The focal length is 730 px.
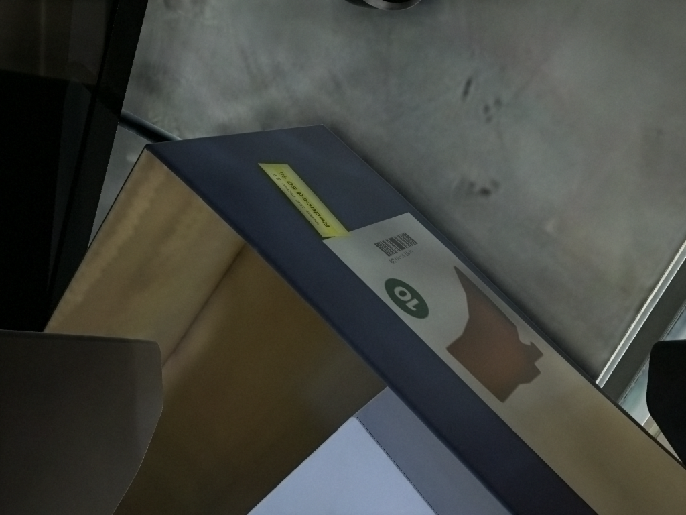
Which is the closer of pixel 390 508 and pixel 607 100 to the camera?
pixel 390 508

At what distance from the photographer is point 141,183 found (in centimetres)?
25.2

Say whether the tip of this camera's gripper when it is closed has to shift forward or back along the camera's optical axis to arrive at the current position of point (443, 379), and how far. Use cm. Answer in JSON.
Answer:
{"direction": "forward", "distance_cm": 12.1}

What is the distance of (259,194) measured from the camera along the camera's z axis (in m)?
0.25

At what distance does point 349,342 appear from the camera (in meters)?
0.21

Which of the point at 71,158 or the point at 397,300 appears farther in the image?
the point at 71,158

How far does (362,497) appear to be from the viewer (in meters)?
0.24

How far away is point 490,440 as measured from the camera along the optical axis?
0.713 ft

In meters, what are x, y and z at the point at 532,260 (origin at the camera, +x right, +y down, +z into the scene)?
(0.079, 0.001, 0.305)

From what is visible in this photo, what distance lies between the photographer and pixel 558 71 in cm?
28.5

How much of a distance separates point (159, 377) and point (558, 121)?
0.23m

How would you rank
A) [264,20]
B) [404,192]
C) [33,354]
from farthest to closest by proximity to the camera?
[264,20] > [404,192] > [33,354]

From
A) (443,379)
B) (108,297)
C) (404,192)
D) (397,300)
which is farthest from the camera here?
(404,192)

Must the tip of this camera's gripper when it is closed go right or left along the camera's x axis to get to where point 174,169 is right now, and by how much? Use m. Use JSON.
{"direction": "left", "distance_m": 0.064}

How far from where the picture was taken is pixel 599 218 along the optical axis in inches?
11.31

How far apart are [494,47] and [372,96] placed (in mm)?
61

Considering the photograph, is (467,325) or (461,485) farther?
(467,325)

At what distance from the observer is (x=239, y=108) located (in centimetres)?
37.2

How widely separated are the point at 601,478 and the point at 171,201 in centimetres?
18.2

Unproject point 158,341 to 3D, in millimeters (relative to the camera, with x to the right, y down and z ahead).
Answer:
(-97, 44, 381)

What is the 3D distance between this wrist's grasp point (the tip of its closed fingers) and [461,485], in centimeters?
15.4

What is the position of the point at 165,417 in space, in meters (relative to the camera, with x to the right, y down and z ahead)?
(-0.104, 0.093, 0.423)

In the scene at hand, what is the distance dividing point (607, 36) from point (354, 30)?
11.2 cm

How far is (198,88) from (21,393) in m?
0.34

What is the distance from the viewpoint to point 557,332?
0.30m

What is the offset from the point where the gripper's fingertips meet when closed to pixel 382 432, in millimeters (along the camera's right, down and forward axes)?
(4, 41, 131)
